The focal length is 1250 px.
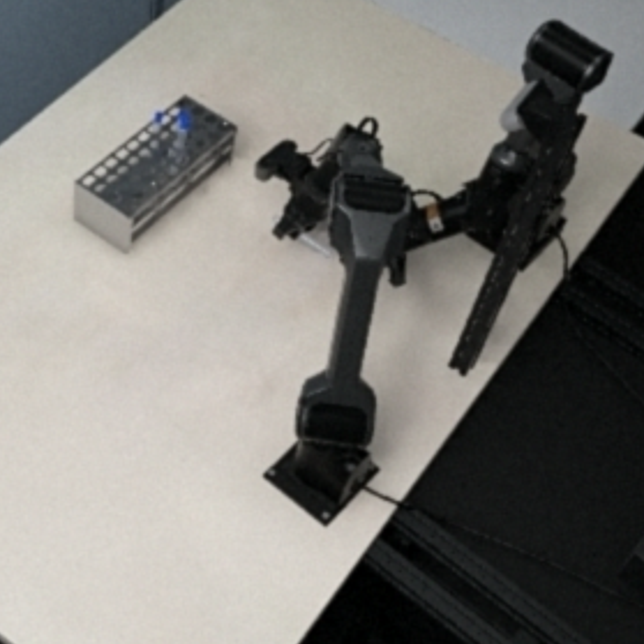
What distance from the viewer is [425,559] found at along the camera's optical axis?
6.345 feet

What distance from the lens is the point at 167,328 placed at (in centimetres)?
184.0

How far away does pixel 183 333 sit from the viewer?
1.839 m

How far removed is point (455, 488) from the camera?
5.879ft

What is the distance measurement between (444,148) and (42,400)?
84.7 cm

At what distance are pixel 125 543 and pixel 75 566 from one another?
0.073 metres

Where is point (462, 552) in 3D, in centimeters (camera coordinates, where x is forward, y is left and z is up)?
(170.6, -18.4, -30.6)

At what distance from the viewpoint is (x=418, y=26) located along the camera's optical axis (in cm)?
236.1

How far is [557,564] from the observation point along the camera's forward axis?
68.43 inches

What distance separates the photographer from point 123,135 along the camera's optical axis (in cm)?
206.8

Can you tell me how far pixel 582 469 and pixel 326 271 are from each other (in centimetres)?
47.7

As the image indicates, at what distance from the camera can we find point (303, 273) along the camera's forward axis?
1.948 metres

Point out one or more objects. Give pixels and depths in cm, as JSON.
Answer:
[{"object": "metal test tube rack", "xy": [151, 188], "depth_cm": 199.9}]

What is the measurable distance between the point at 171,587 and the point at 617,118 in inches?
48.12

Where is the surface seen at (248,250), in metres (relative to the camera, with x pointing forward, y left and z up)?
(1.958, 0.117, 0.112)
